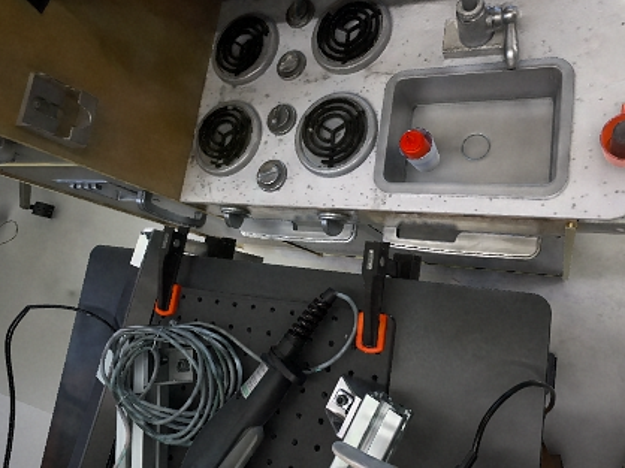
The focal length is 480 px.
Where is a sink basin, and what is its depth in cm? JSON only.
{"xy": [510, 138], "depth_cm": 68.4}
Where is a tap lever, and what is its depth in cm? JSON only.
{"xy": [513, 18], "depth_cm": 60.1}
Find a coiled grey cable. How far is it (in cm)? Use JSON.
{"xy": [126, 395], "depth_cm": 50.3}
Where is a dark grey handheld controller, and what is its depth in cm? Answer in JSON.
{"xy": [220, 440], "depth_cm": 46.8}
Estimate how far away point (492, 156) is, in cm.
68.9
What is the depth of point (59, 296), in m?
1.710
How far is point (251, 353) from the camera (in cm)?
51.8
